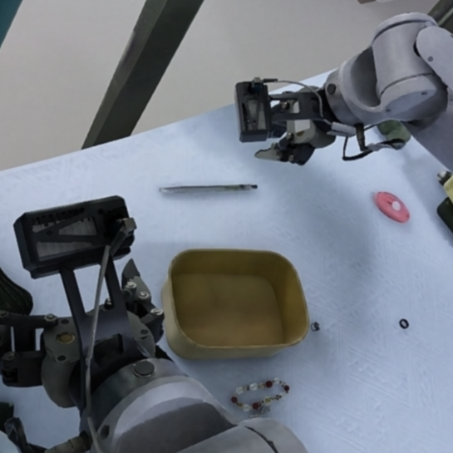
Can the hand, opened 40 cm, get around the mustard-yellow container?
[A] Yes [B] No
[A] Yes
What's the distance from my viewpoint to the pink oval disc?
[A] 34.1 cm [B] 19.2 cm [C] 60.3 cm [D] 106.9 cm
[D] 106.9 cm
